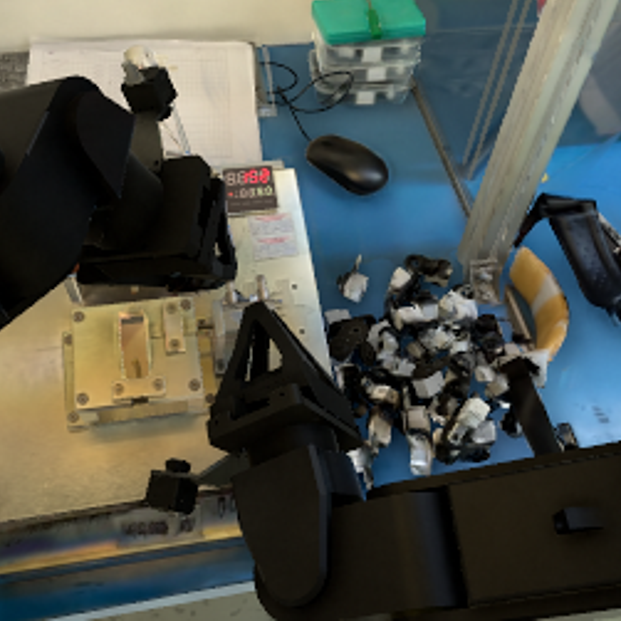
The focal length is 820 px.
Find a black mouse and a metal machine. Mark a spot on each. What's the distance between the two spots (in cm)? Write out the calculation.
Black mouse: pixel (352, 174), depth ≈ 99.1 cm
Metal machine: pixel (100, 340), depth ≈ 63.1 cm
Offset across the image ≈ 26.8 cm
Depth offset = 99.1 - 63.1 = 36.0 cm
Straight-line distance = √(offset across the image² + depth offset²) = √(26.8² + 36.0²) = 44.9 cm
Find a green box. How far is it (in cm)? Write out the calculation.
Location: (337, 21)
Edges: (314, 24), (420, 10)
Size in the image = √((420 - 314)² + (24 - 10)²) = 107 px
Actual size ≈ 14.0 cm
Depth = focal length · actual size / size in the image = 820 · 14.0 / 107 = 107.3 cm
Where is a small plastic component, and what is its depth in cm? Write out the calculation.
Location: (456, 384)
Edges: (453, 398), (464, 351)
Size in the image = √((464 - 453)² + (398 - 351)²) = 48 px
Actual size ≈ 4.7 cm
Depth = focal length · actual size / size in the image = 820 · 4.7 / 48 = 80.3 cm
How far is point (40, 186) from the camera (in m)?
0.394
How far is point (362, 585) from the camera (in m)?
0.431
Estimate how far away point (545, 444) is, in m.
0.765
